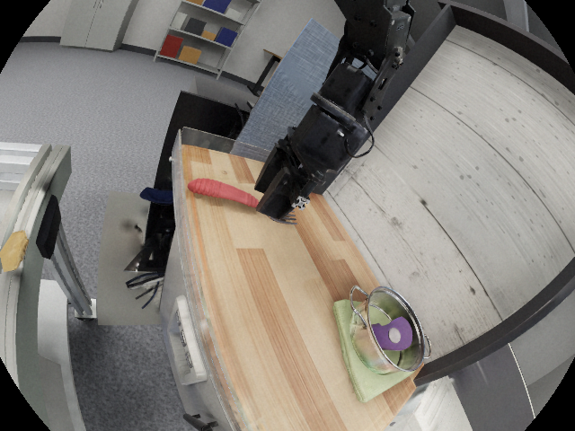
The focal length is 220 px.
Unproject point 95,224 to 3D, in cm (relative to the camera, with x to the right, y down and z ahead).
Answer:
(-66.0, 2.9, 55.8)

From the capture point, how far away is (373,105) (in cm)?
15.1

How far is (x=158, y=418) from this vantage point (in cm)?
30.6

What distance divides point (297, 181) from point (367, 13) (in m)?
0.13

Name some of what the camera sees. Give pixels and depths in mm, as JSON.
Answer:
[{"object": "fork", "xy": [208, 189], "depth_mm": 210}, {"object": "silver metal container", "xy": [393, 305], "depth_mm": 217}, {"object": "green cloth", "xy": [360, 382], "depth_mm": 142}]

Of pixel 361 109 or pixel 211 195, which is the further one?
pixel 211 195

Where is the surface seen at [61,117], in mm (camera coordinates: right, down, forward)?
(-1296, -564, 691)

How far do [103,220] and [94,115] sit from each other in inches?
33.56

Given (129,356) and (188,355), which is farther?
(129,356)

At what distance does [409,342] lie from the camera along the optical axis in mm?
178

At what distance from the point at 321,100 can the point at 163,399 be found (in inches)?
26.47

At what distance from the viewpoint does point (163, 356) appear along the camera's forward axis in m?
0.44

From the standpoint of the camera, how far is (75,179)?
589 millimetres

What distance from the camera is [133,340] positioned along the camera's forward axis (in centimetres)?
41.9

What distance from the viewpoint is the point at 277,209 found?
0.19 meters

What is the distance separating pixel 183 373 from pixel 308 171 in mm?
372

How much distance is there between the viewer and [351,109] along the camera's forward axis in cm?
14.7

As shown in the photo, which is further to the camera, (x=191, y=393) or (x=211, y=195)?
(x=191, y=393)
